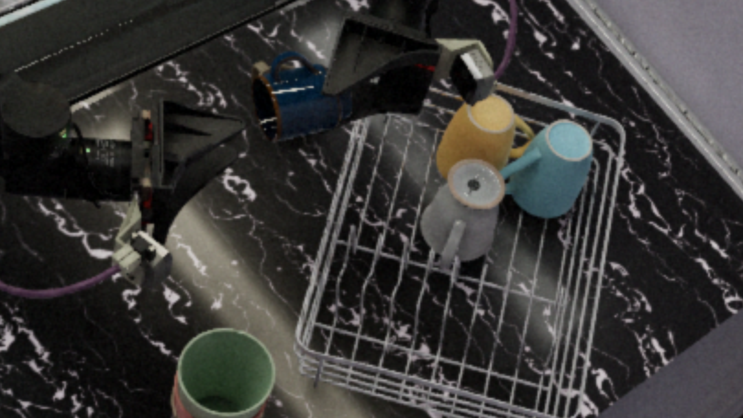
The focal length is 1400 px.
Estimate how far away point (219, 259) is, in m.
1.543
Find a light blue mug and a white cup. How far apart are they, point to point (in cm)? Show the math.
Light blue mug: at (560, 151), depth ~ 158.9 cm
White cup: at (465, 206), depth ~ 152.6 cm
Gap across the image ~ 12.4 cm
Depth gap = 158.9 - 152.6 = 6.3 cm
Distance = sqrt(gap across the image**2 + depth gap**2) = sqrt(12.4**2 + 6.3**2) = 13.9 cm
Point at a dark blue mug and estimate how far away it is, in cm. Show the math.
Pixel: (298, 90)
Edge pixels: (290, 51), (310, 133)
Apparent size = sqrt((310 - 290)**2 + (133 - 51)**2) = 84 px
Real size ~ 8.0 cm
Distance from the camera = focal length * real size / apparent size = 1400 * 8.0 / 84 = 133.3 cm
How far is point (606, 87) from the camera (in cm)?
181.6
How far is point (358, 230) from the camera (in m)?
1.583
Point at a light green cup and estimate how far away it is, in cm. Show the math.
Pixel: (226, 360)
Edge pixels: (178, 377), (274, 377)
Apparent size = 274 - 178 = 96 px
Real size ~ 8.9 cm
Distance from the camera = focal length * real size / apparent size = 1400 * 8.9 / 96 = 129.8 cm
